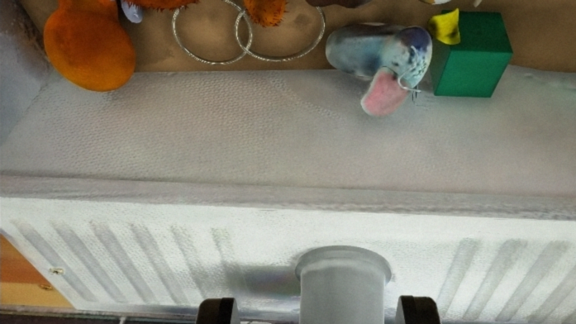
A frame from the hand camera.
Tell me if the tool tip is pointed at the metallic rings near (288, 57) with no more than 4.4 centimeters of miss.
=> Yep.
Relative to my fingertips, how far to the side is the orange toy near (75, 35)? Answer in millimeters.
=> Left: 104 millimeters.
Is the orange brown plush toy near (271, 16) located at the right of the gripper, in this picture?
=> Nope.
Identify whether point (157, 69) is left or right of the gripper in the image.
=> Left.
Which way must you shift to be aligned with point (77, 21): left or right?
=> Left.
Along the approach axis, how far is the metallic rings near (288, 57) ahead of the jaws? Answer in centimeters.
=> 17.1 centimeters.
